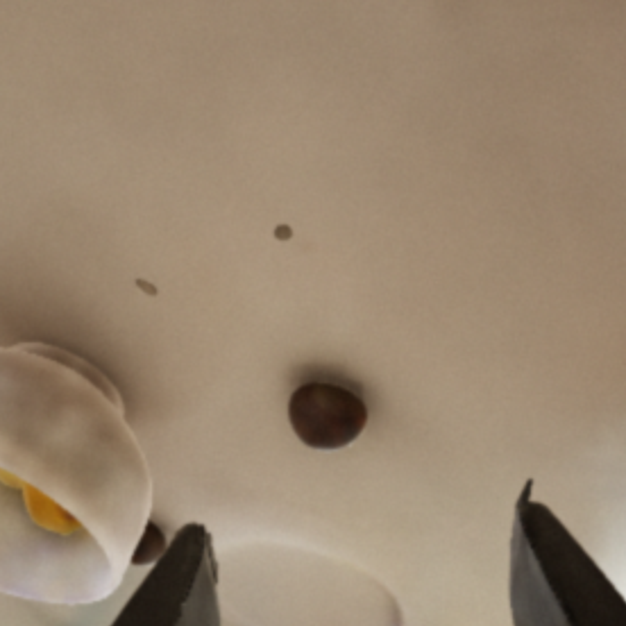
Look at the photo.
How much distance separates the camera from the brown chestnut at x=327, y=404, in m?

Looks like 0.240 metres.

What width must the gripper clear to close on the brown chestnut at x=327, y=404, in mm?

roughly 28 millimetres

